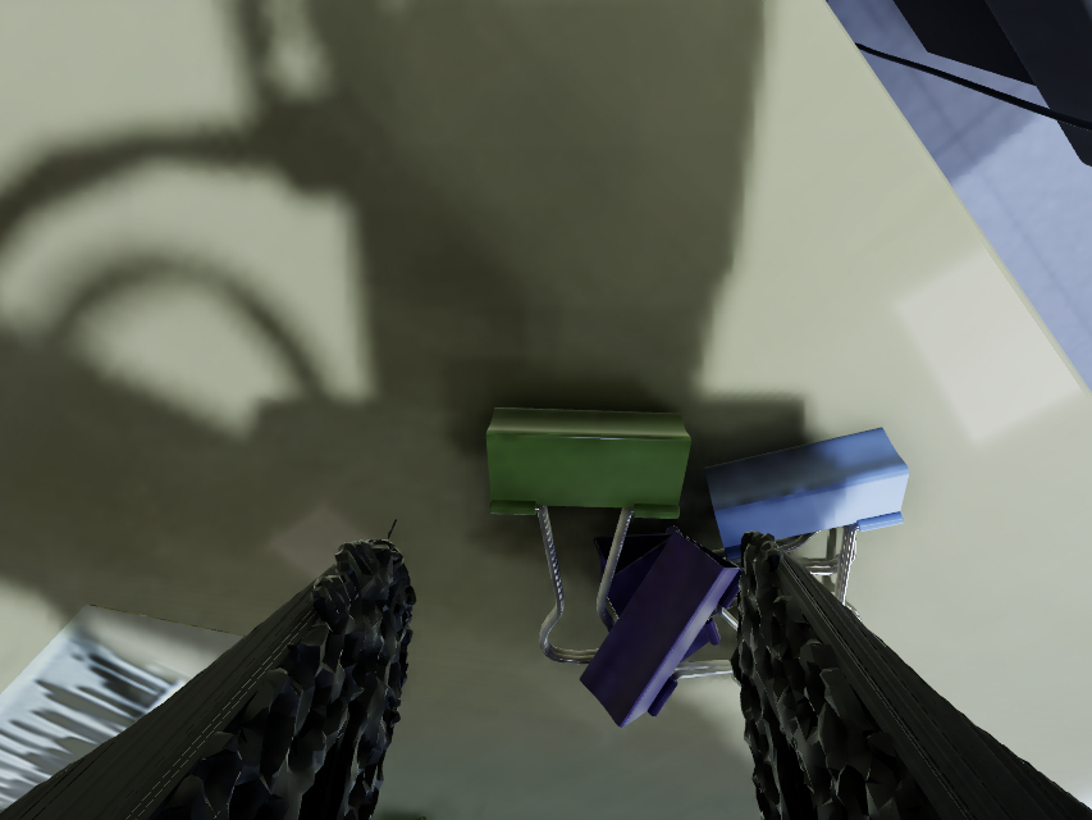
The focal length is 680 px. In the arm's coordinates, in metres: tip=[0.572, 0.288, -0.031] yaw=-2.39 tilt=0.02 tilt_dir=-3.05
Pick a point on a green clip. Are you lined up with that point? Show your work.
Green clip: at (542, 467)
Spot straight below the gripper: (572, 456)
Error right in the image ≈ -0.005 m
Error up in the image ≈ -0.002 m
Image right, in the arm's axes = (cos(yaw), sin(yaw)) = (cos(-2.39), sin(-2.39)) = (-0.731, -0.683)
Image up, in the arm's axes = (-sin(yaw), cos(yaw)) = (0.683, -0.731)
Move = error right × image right + error up × image up = -0.005 × (-0.731, -0.683) + (-0.002) × (0.683, -0.731) = (0.002, 0.005) m
New position = tip + move = (0.572, 0.288) + (0.002, 0.005) = (0.574, 0.293) m
Length of the move = √(0.002² + 0.005²) = 0.005 m
Lined up (within 0.02 m)? 0.005 < 0.02, so yes
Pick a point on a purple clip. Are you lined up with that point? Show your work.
Purple clip: at (689, 572)
Spot straight below the gripper: (572, 456)
Error right in the image ≈ 0.020 m
Error up in the image ≈ -0.023 m
Image right, in the arm's axes = (cos(yaw), sin(yaw)) = (cos(-2.39), sin(-2.39)) = (-0.731, -0.683)
Image up, in the arm's axes = (-sin(yaw), cos(yaw)) = (0.683, -0.731)
Move = error right × image right + error up × image up = 0.020 × (-0.731, -0.683) + (-0.023) × (0.683, -0.731) = (-0.030, 0.003) m
New position = tip + move = (0.572, 0.288) + (-0.030, 0.003) = (0.542, 0.291) m
Length of the move = √((-0.030)² + 0.003²) = 0.030 m
Lined up (within 0.02 m)? 0.030 ≥ 0.02, so no
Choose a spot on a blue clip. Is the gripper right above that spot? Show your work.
Blue clip: at (791, 502)
Spot straight below the gripper: (572, 456)
Error right in the image ≈ 0.036 m
Error up in the image ≈ -0.011 m
Image right, in the arm's axes = (cos(yaw), sin(yaw)) = (cos(-2.39), sin(-2.39)) = (-0.731, -0.683)
Image up, in the arm's axes = (-sin(yaw), cos(yaw)) = (0.683, -0.731)
Move = error right × image right + error up × image up = 0.036 × (-0.731, -0.683) + (-0.011) × (0.683, -0.731) = (-0.034, -0.017) m
New position = tip + move = (0.572, 0.288) + (-0.034, -0.017) = (0.538, 0.271) m
Length of the move = √((-0.034)² + (-0.017)²) = 0.038 m
Lined up (within 0.02 m)? 0.038 ≥ 0.02, so no
